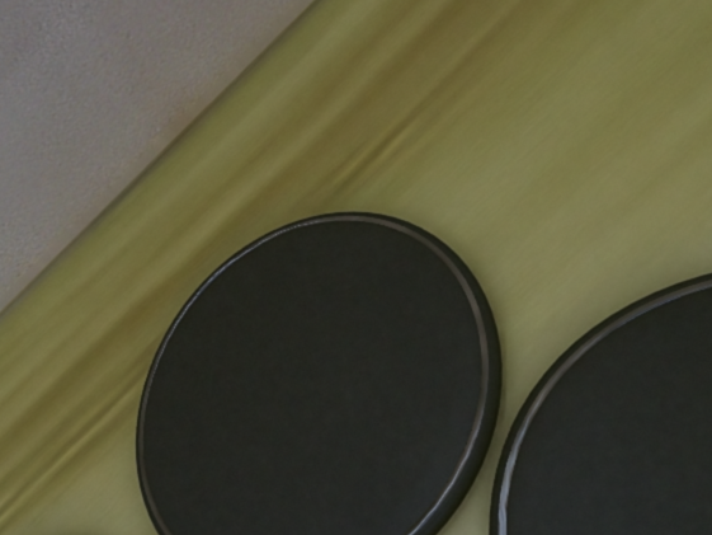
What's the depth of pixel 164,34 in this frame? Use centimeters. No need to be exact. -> Estimated at 26 centimeters.
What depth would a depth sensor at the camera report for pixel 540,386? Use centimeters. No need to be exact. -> Maybe 16 centimeters.
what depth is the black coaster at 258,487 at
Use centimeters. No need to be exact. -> Maybe 18 centimeters.
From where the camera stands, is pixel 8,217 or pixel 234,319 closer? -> Pixel 234,319 is closer.
